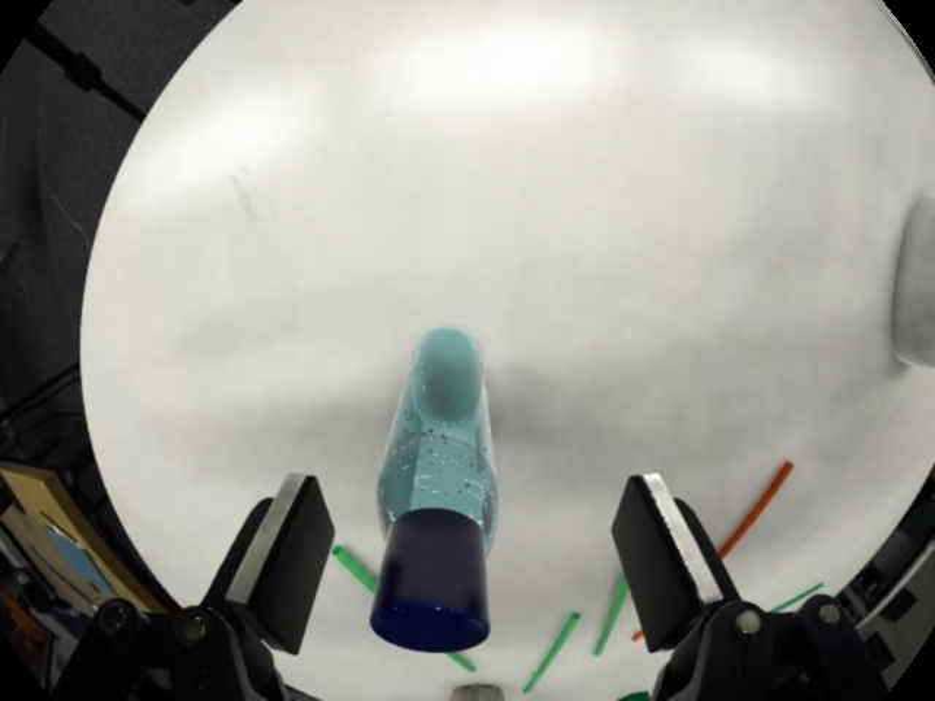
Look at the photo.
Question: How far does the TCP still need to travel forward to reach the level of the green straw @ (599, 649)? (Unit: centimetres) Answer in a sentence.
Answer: Looking down the gripper's axis, the fingertips are behind the green straw @ (599, 649) by 6.7 centimetres.

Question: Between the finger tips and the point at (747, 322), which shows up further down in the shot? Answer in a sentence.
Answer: In the shot, the finger tips appear further down.

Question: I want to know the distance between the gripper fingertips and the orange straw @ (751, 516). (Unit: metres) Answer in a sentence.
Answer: Right now, the orange straw @ (751, 516) is 0.265 metres from the gripper tips.

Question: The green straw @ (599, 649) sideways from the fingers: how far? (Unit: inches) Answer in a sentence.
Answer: Compared with the fingertips, the green straw @ (599, 649) sits off to the side by 5.3 inches to the right.

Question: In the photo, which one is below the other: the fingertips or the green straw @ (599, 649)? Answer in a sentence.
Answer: The green straw @ (599, 649) appears below the fingertips in the photo.

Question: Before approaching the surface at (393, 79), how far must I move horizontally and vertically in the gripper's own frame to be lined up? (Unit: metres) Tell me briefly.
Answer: It's 0.029 metres to the left and 0.118 metres up.

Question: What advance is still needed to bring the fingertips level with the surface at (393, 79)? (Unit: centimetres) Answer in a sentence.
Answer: The remaining forward travel before the fingers are even with the surface at (393, 79) is 7.9 centimetres.

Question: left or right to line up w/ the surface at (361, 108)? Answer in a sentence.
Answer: To grasp the surface at (361, 108), the jaws have to slide left.

